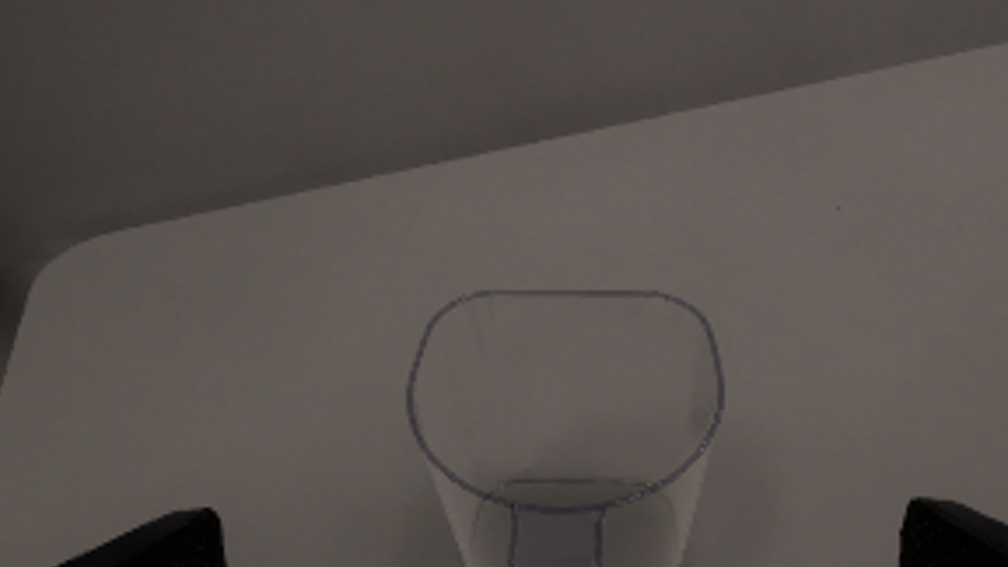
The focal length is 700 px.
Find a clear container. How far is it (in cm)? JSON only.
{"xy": [572, 551], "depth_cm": 12.7}
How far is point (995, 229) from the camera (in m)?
0.32
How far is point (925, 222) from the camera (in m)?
0.33
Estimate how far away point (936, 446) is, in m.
0.23
